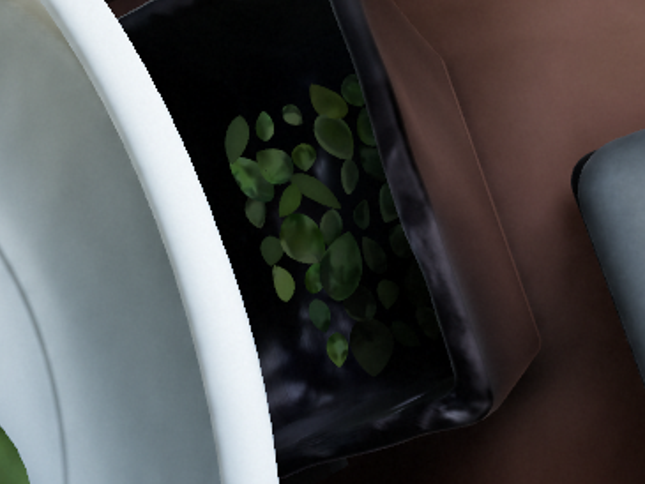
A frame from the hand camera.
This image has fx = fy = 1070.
Depth estimate for the black trash bin at (310, 18), please.
(1) 159.9 cm
(2) 34.7 cm
(3) 74.5 cm
Answer:
3
Report the depth value at the point at (509, 188).
(1) 93.8 cm
(2) 46.4 cm
(3) 383.0 cm
(4) 189.5 cm
Answer:
1
What is the distance between the camera and the fallen leaf at (301, 248)?
(1) 79.9 cm
(2) 55.2 cm
Answer:
1
Okay, the point at (66, 103) versus the point at (638, 85): which one's closer to the camera?
(1) the point at (638, 85)
(2) the point at (66, 103)
Answer:
2
How far do you reckon the point at (509, 188) is from the fallen leaf at (301, 248)?
(1) 37.3 cm
(2) 59.6 cm
(3) 23.3 cm
Answer:
3
what is distance of the point at (202, 430) to the camera
(1) 19.6 cm
(2) 40.1 cm
(3) 82.1 cm
(4) 168.0 cm
Answer:
1
i need the depth for the point at (242, 82)
(1) 32.9 cm
(2) 20.9 cm
(3) 81.2 cm
(4) 51.7 cm
Answer:
3
